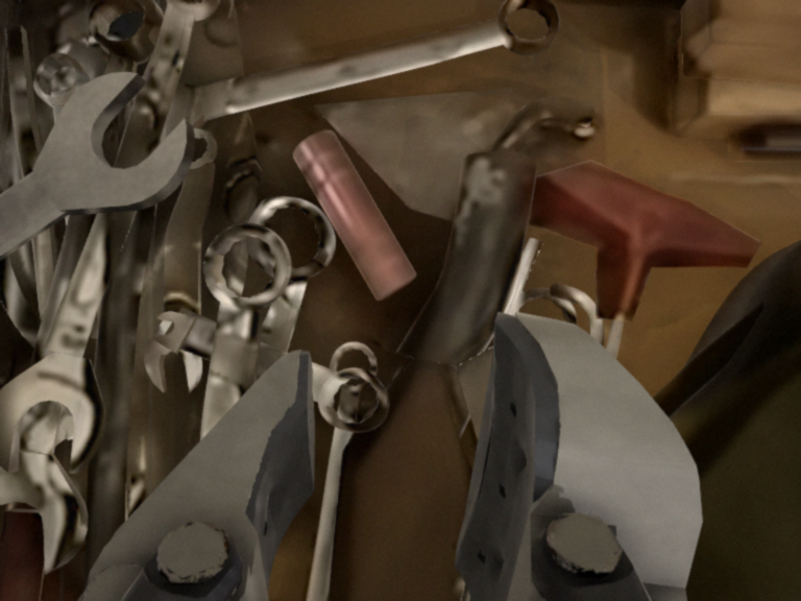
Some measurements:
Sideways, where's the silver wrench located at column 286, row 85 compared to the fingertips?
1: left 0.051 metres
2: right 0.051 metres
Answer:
1
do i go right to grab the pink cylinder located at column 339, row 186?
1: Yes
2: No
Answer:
2
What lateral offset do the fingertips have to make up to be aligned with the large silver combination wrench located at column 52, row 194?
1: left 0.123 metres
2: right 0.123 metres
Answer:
1
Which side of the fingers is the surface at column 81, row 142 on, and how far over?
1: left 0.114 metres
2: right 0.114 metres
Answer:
1
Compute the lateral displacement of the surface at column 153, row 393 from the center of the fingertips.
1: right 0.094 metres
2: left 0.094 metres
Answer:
2
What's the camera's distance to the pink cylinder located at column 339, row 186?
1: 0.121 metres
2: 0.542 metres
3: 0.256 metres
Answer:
3
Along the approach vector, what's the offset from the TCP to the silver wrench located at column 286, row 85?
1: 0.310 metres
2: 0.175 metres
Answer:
2
